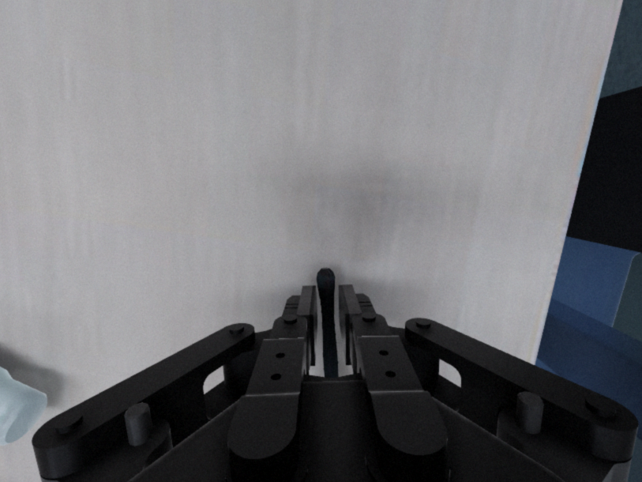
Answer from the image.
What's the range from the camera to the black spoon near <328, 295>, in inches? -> Approximately 6.1 in.
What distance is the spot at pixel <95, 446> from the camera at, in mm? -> Approximately 67 mm.
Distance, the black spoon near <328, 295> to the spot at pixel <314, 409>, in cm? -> Approximately 8.4 cm.
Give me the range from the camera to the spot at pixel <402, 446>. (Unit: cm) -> Approximately 5.1 cm.
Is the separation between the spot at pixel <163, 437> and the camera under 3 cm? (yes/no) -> No.
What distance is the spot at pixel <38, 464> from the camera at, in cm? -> Approximately 6.3 cm.
